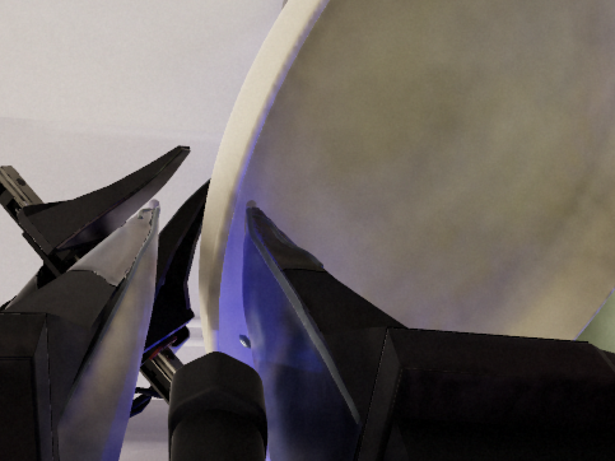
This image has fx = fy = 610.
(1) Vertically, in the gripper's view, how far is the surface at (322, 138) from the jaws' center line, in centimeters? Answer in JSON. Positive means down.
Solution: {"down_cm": -1.3}
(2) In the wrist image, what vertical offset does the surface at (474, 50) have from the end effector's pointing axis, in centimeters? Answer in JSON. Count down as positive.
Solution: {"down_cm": -2.9}
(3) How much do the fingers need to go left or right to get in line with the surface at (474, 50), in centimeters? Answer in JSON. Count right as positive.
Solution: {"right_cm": 7.6}
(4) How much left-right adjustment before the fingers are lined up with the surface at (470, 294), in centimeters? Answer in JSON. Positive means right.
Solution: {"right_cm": 9.8}
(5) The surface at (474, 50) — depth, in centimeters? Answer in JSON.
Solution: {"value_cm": 16.8}
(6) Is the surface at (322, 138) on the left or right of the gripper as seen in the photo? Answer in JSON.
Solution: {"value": "right"}
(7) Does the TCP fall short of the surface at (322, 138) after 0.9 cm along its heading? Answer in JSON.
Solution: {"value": true}
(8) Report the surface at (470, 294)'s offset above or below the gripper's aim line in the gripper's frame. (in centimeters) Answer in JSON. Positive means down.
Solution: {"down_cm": 6.8}
